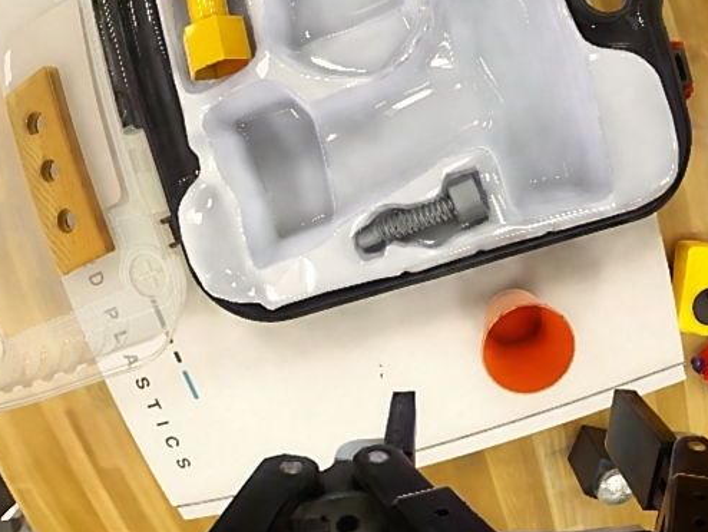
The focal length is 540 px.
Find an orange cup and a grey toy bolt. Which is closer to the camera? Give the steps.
Orange cup: at (536, 363), depth ≈ 25.2 cm
Grey toy bolt: at (466, 208), depth ≈ 20.4 cm
Compare the depths: 20.4 < 25.2
Closer to the camera: grey toy bolt
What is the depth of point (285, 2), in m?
0.211
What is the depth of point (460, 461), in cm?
42.3
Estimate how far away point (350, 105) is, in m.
0.217
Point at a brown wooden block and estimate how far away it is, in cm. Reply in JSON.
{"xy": [40, 98], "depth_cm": 23.3}
